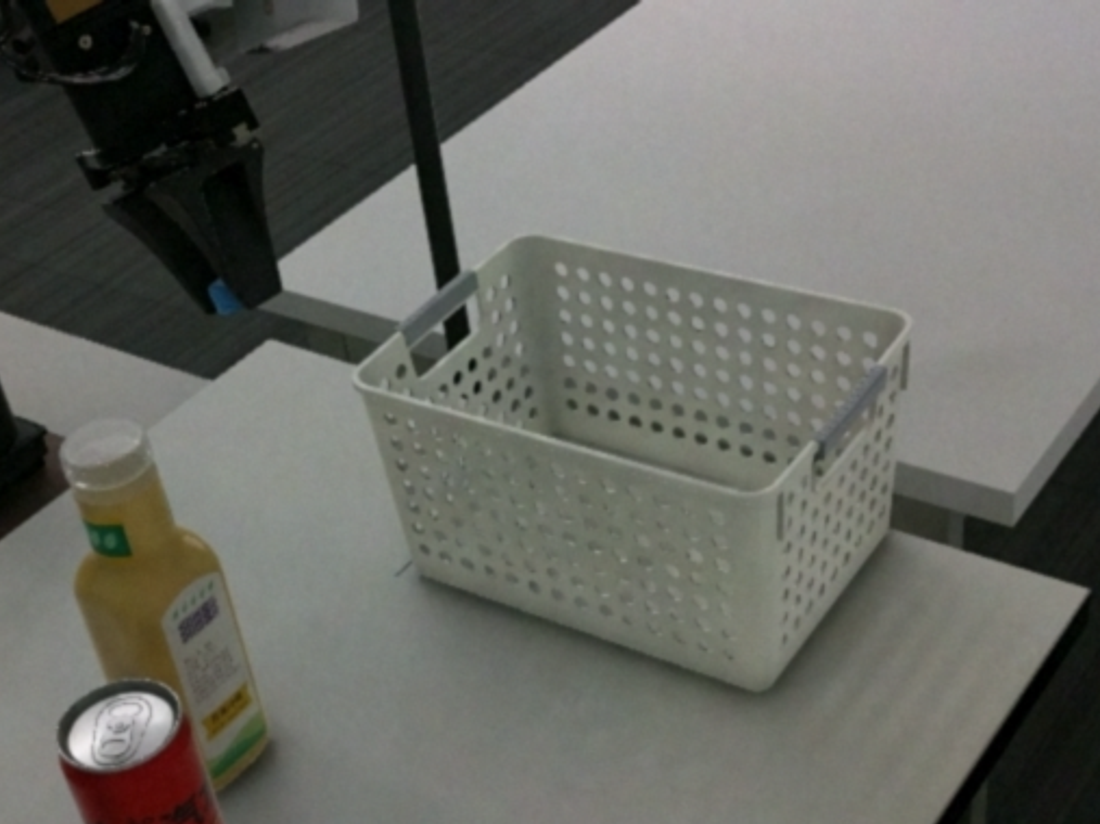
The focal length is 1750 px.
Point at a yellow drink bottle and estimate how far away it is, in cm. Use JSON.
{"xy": [187, 621], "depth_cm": 84.1}
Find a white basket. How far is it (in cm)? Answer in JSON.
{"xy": [753, 569], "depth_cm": 84.5}
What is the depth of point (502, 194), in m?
1.375
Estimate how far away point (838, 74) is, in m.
1.464
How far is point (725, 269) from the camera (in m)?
1.239
